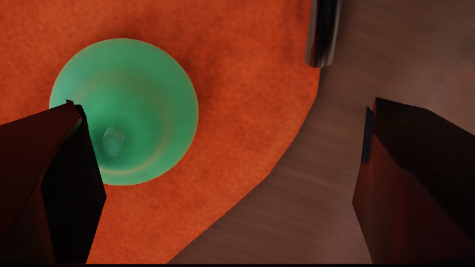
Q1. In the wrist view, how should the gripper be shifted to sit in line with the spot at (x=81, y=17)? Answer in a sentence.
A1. In the plane at right angles to the fingers, the tool must move to align with the spot at (x=81, y=17) by 0.044 meters left and 0.019 meters up.

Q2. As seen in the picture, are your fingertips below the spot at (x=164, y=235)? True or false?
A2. False.

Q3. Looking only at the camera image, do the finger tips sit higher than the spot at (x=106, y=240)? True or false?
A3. True.

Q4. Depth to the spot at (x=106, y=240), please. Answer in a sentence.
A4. The spot at (x=106, y=240) sits 0.172 meters from the camera.

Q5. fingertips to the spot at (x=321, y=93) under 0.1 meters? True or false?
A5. True

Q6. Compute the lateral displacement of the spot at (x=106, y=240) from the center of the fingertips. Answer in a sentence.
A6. The left/right displacement of the spot at (x=106, y=240) relative to the tool tip is 0.047 meters left.

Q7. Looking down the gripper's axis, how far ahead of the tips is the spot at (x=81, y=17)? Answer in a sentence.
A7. Projected onto the approach axis, the distance from the fingertips to the spot at (x=81, y=17) comes to 0.055 meters.

